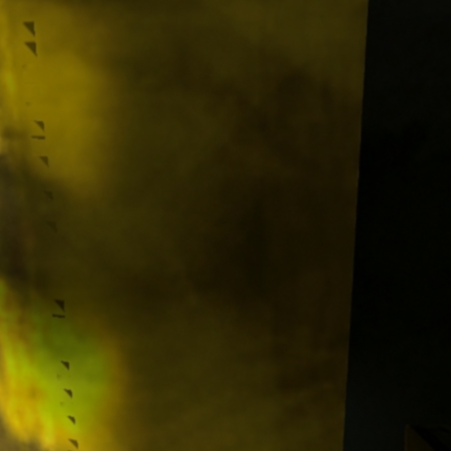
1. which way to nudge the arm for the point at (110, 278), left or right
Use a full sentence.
The lateral correction needed for the point at (110, 278) is to the left.
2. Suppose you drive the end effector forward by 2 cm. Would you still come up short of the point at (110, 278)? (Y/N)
Y
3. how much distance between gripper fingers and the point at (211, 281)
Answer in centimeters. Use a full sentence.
The gap from the gripper tips to the point at (211, 281) is around 4.4 cm.
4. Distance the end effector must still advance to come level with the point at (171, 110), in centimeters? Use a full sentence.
Measured along the approach axis, the fingertips are short of the point at (171, 110) by 1.7 cm.
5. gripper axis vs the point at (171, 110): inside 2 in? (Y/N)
N
